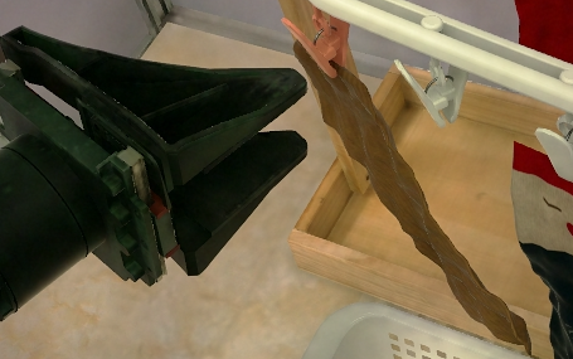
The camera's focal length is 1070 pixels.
**Determine the distance from the brown sock @ 399,188 to the white plastic basket @ 358,341. Report lengths in centimeters.**
27.6

**Where along the depth axis is the brown sock @ 399,188, counting from the camera (centimeters)?**
63.8

**What's the camera depth reading for the white clip hanger @ 418,35 (centimeters)?**
48.8

**Where along the depth axis is point 90,246, counting from the camera (centimeters)?**
44.1

**hey which is further back, the white plastic basket @ 358,341 or point 156,341**
point 156,341

